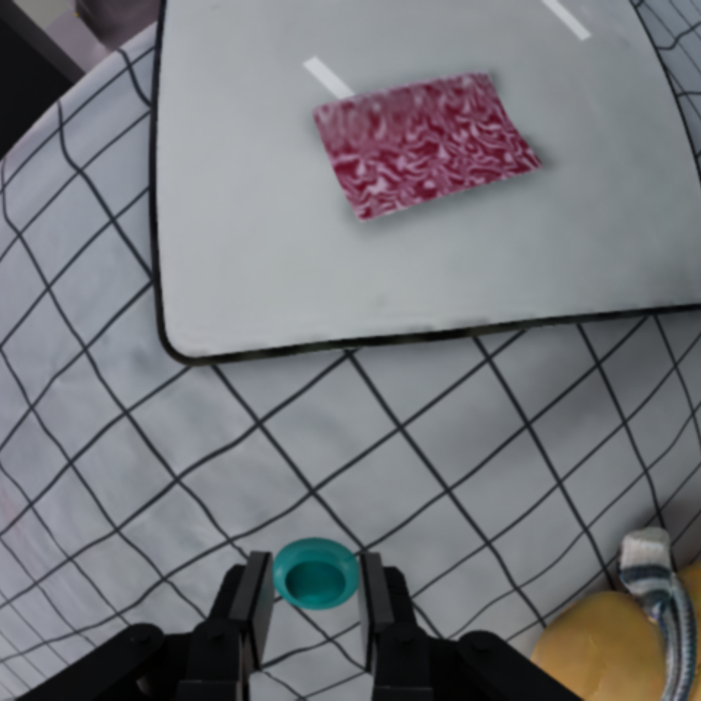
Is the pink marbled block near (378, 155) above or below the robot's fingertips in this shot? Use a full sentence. In the shot, the pink marbled block near (378, 155) is above the robot's fingertips.
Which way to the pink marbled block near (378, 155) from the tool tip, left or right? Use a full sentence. The lateral correction needed for the pink marbled block near (378, 155) is to the right.
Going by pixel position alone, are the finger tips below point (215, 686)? No.
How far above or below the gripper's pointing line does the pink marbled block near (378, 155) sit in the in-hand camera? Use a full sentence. In tool coordinates, the vertical delta from the gripper's pointing axis to the pink marbled block near (378, 155) is 6.0 inches up.
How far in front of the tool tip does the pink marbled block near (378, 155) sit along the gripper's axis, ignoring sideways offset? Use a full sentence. The remaining forward travel before the fingers are even with the pink marbled block near (378, 155) is 1.9 inches.
